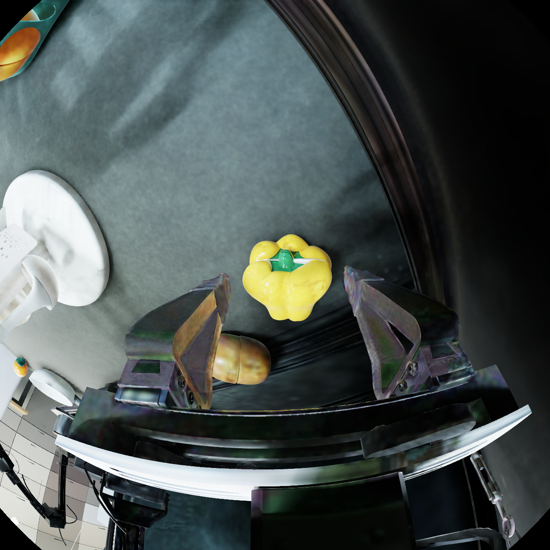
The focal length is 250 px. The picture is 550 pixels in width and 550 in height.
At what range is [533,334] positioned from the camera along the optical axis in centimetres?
6.1

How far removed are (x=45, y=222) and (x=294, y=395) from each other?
0.338 metres

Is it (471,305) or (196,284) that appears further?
(196,284)

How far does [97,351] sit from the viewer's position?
0.849 ft

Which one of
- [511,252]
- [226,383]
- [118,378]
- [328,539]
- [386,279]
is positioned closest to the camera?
[328,539]

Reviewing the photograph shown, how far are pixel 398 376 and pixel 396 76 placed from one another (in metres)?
0.138

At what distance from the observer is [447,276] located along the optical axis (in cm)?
17.7

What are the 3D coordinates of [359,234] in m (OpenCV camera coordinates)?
(0.058, -0.028, 0.161)

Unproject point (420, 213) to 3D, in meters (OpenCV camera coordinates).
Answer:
(0.088, -0.037, 0.131)

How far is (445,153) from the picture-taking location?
0.270ft

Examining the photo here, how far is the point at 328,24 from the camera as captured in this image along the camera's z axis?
2.79 inches

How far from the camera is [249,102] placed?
111mm

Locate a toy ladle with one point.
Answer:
(39, 281)

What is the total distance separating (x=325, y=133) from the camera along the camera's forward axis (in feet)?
0.400

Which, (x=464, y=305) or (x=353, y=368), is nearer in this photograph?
(x=464, y=305)

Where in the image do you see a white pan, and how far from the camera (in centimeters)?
[63,390], 31.8 centimeters

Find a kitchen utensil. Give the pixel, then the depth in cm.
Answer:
[8,265], 9.2 cm

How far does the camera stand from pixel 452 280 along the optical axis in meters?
0.167

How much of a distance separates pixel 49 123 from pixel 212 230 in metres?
0.155

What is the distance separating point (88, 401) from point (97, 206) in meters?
0.142
